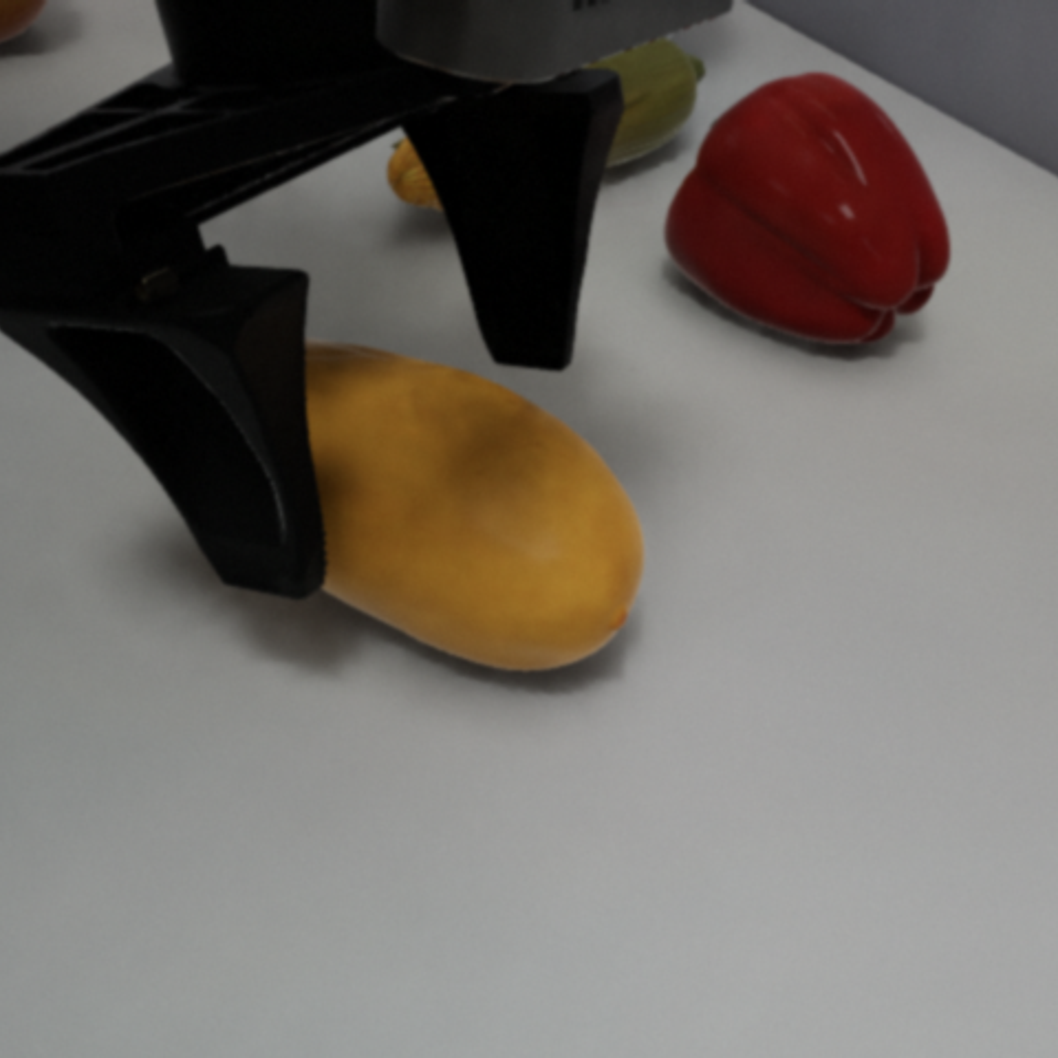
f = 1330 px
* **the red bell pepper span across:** 0.090 m
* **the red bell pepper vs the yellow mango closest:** the yellow mango
